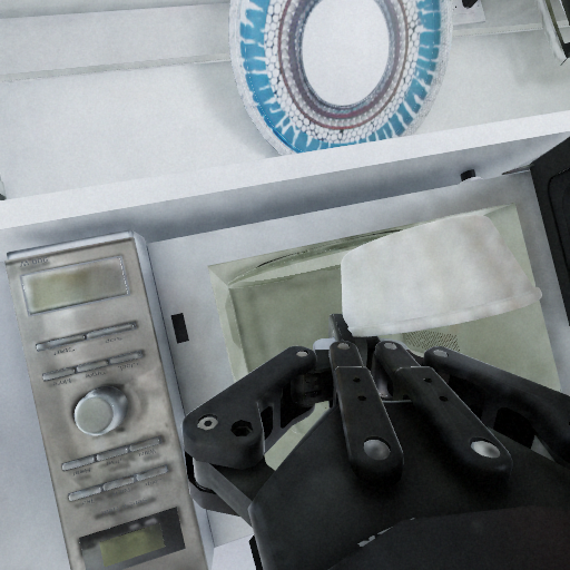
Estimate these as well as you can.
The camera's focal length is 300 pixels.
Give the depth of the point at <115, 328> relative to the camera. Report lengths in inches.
Around 8.2 inches

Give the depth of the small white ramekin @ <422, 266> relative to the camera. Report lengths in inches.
Around 4.8 inches

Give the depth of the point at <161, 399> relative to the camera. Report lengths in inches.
Around 8.4 inches

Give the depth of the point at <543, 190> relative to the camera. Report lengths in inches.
Around 10.9 inches

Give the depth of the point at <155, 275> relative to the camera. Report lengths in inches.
Around 9.6 inches

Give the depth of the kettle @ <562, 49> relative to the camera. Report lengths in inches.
Around 24.8 inches

